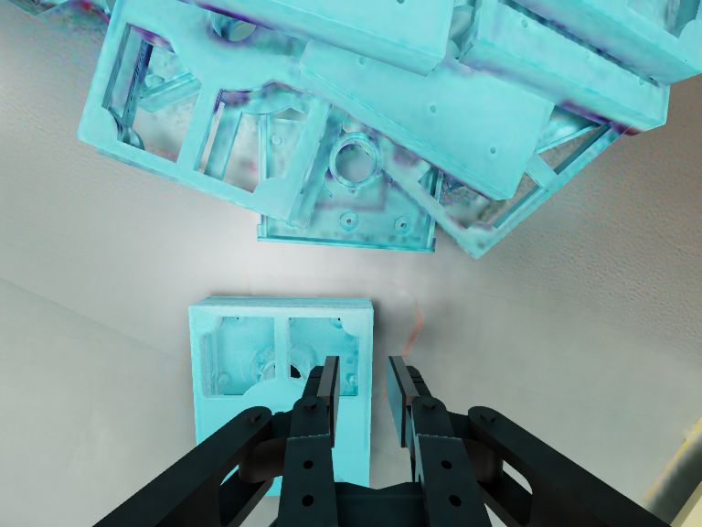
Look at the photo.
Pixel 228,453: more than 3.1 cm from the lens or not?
yes
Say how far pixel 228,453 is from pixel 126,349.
approximately 13.8 cm
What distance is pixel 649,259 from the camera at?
approximately 16.2 cm
